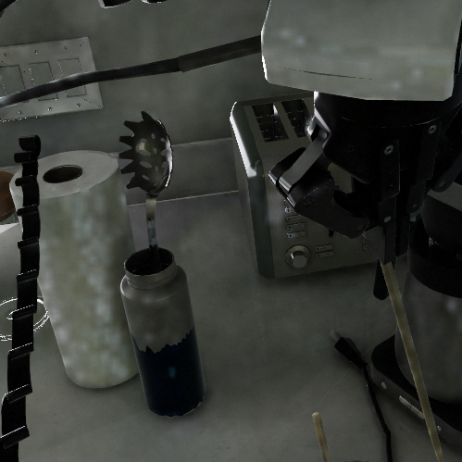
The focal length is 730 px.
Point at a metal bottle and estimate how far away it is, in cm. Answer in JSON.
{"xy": [175, 365], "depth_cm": 82.7}
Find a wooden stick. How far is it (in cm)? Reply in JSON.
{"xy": [403, 330], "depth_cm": 45.9}
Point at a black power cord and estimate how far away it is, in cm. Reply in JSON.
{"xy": [348, 350], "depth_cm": 91.9}
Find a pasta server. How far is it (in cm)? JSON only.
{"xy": [134, 142], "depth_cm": 81.7}
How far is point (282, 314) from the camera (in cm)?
101.9
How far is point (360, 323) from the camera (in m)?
0.99
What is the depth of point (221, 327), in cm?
100.4
